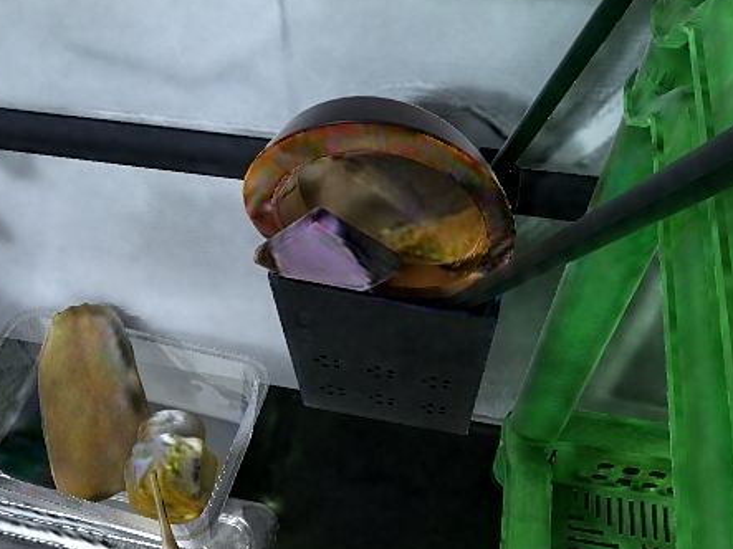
Depth-wise, which is further back, the small yellow-brown block seen at [171, 488] or the spot at pixel [20, 448]? the spot at pixel [20, 448]
How far would I have to move to get from the black utensil holder seen at [338, 369] to the small yellow-brown block seen at [171, 488] in a straight line, in inches? around 4.9 inches
What distance is the black utensil holder seen at [338, 369] from the camera at, in inches? around 12.3 inches
Estimate the distance from the camera to the spot at pixel [55, 396]. [inches] around 16.2 inches
which is nearer, the spot at pixel [705, 207] or the spot at pixel [227, 146] the spot at pixel [705, 207]
The spot at pixel [467, 394] is how far from the camera, in inches? around 11.9 inches
How far away does the spot at pixel [679, 58] sit from the point where this was shot, in inches? around 7.8 inches
